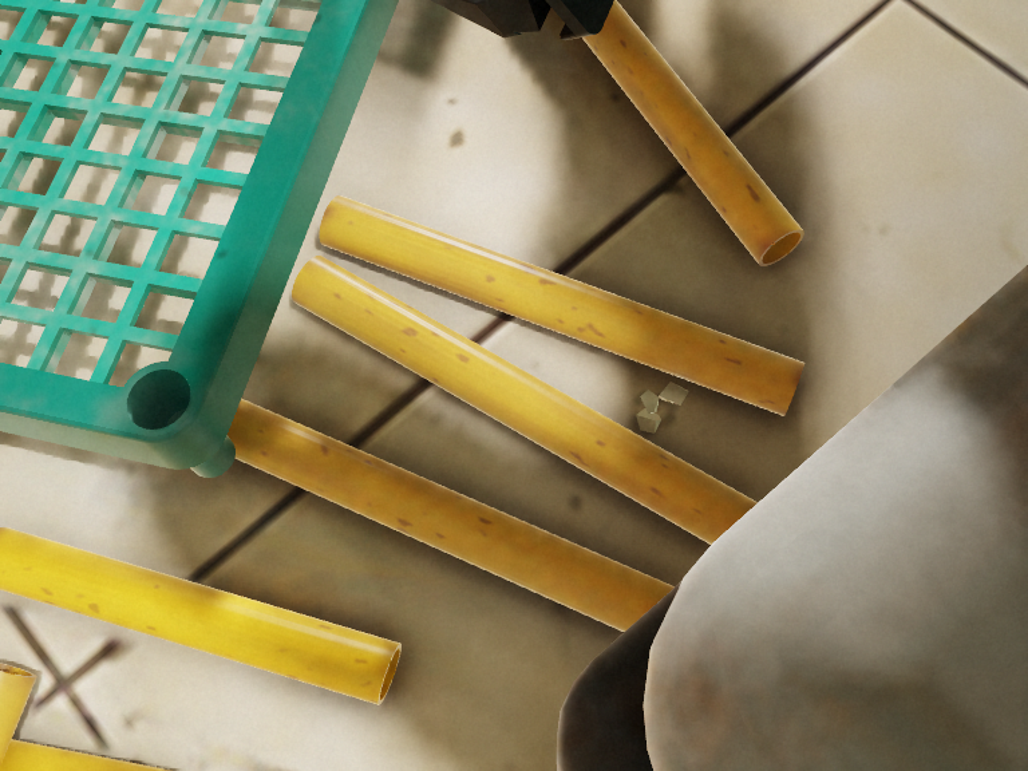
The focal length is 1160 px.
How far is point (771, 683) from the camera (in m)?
0.178
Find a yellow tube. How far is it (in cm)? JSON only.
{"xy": [561, 578], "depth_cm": 36.3}
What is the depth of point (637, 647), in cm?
26.6
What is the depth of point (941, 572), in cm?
17.8
